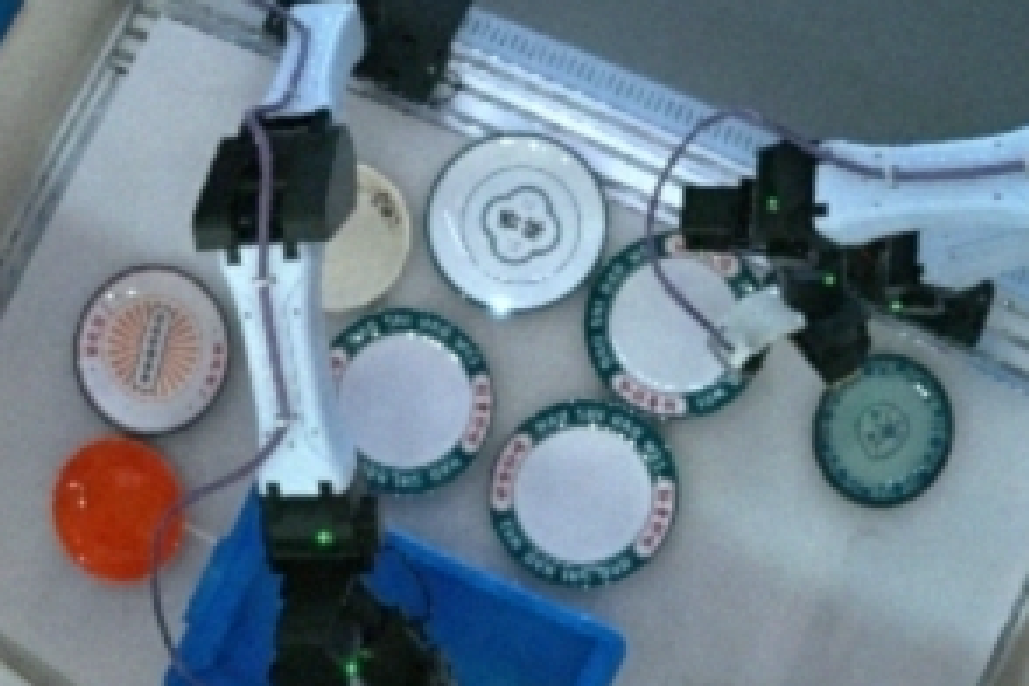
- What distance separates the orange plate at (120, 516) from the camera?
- 95.2 cm
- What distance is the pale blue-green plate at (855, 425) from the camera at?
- 85.1 cm
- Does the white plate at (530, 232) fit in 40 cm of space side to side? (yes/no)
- yes
